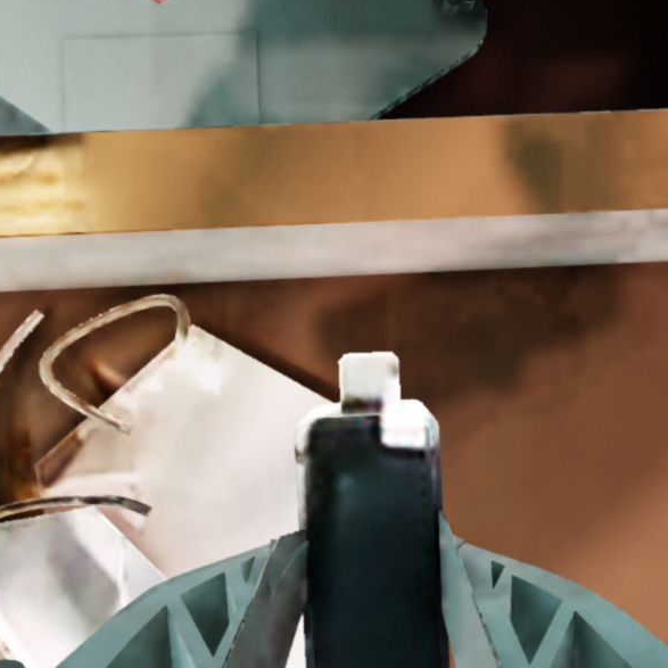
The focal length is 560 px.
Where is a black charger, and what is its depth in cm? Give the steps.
Pixel: (374, 596)
Opposite edges: (306, 562), (440, 555)
Span in pixels = sqrt((440 - 306)**2 + (562 - 555)**2) = 134 px
Physical span ~ 2.6 cm
Distance from the camera = focal length * physical span / span in pixels = 560 * 2.6 / 134 = 10.9 cm
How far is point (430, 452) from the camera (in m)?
0.106
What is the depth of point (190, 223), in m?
0.119
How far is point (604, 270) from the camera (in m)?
0.206
